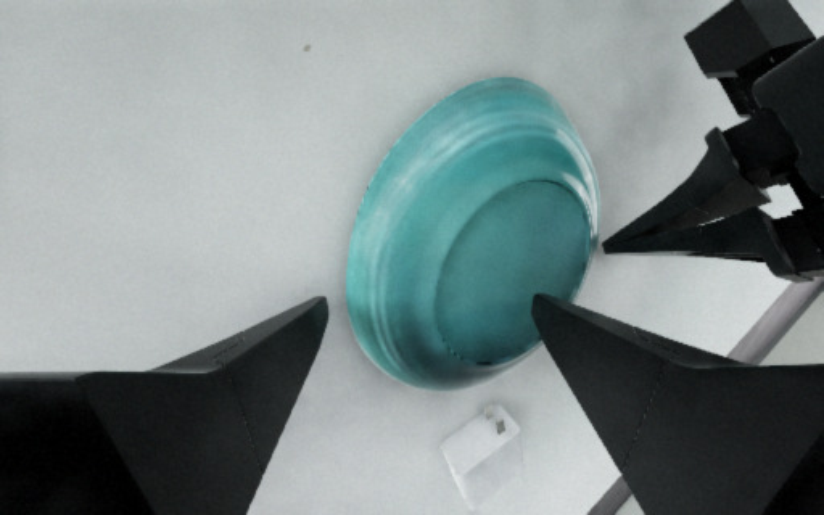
In the direction the gripper is pointing, how far off is the white charger, in centimetres? Leave out the unit. -> 3.5
In the direction the gripper is pointing, how far off is the spot at pixel [325, 119], in centimetres? Leave out the unit. -> 1.3
You're trying to reach the white charger. Move left or right? -> right
What horizontal-and-vertical displacement aligns the gripper with the spot at pixel [321, 127], in centimetres? Leave out the unit. Positive means right and down. -> (-4.2, -7.0)
Compute the x-y correction (end-effector frame, no approach) needed to point the gripper at the spot at pixel [728, 63]. I need it in centimetres. Leave out the unit. Use signs: + is right and down. -> (13.7, -10.1)
How much more forward travel do the fingers need to be level with the spot at pixel [728, 63], in centimetres? Leave out the unit. -> 4.4
Is the spot at pixel [325, 119] to the gripper's left or to its right? -> left
What's the along-axis gap between the gripper tips and the spot at pixel [321, 127], in centimetres? Leave out the unit. -> 1.2
